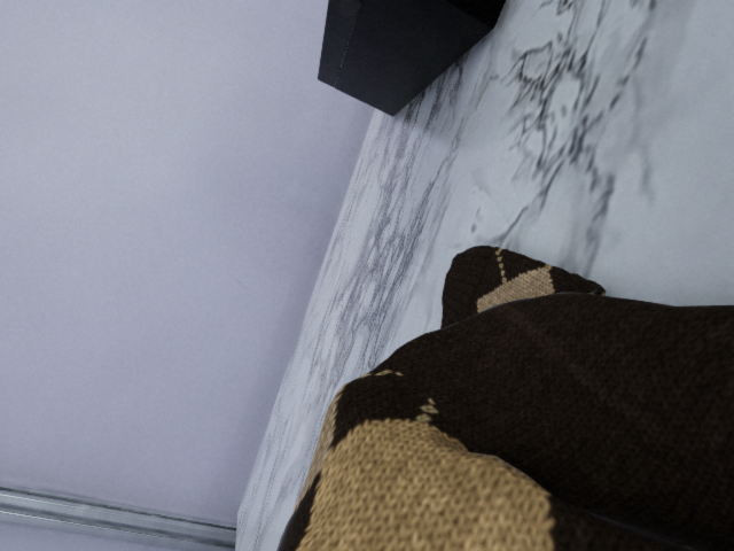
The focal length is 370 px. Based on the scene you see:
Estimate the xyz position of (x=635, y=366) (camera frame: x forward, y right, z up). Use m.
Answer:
(0.050, 0.036, -0.012)

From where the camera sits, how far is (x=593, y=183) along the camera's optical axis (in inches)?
3.87

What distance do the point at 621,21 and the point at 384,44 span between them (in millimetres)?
206

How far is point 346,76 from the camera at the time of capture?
0.375m

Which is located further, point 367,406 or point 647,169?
point 647,169

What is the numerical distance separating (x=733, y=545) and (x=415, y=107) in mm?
356

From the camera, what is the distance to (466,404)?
0.206 ft

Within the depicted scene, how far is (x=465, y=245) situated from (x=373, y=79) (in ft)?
0.886

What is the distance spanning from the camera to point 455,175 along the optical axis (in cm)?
19.2

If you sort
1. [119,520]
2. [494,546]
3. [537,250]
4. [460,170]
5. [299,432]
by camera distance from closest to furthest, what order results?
[494,546], [537,250], [460,170], [299,432], [119,520]

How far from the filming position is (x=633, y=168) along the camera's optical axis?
8.8 centimetres

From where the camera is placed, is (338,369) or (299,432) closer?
(338,369)

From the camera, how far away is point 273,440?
0.449 meters

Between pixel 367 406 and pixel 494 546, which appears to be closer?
pixel 494 546

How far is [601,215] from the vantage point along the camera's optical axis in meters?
0.092

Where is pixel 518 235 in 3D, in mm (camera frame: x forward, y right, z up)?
(122, 50, 13)

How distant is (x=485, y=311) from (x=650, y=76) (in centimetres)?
7.6

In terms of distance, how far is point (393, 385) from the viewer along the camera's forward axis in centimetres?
6.8

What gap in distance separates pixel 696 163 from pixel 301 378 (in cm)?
39.9

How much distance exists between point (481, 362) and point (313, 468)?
3.5 cm

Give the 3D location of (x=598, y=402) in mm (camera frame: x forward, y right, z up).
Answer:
(54, 34, -19)

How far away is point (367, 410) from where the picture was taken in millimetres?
63

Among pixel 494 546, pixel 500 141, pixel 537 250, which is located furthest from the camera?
pixel 500 141
